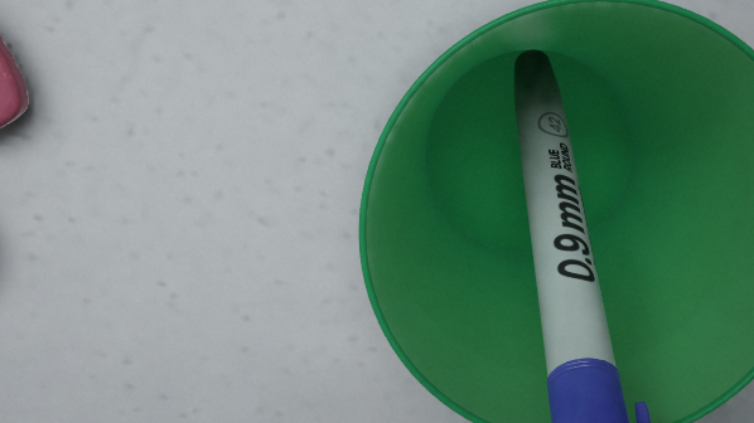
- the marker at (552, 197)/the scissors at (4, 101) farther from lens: The scissors
